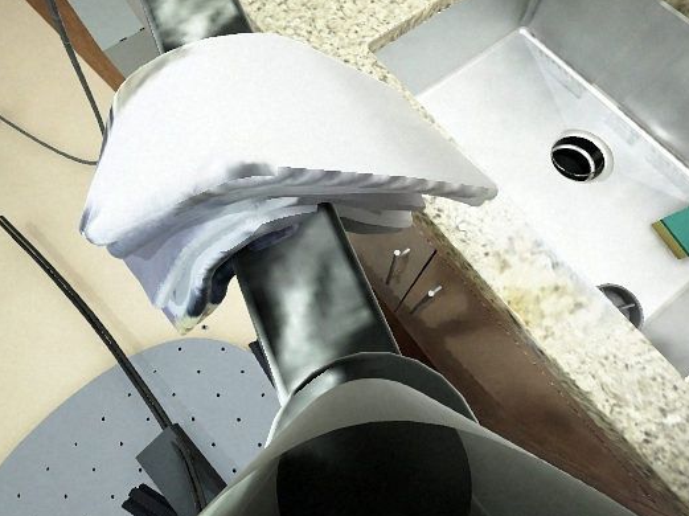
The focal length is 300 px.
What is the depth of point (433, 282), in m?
0.527
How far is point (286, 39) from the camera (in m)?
0.064
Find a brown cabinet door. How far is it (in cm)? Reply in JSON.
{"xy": [525, 392], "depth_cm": 48.3}
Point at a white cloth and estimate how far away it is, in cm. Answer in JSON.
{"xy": [274, 121], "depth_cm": 4.9}
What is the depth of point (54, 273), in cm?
39.2
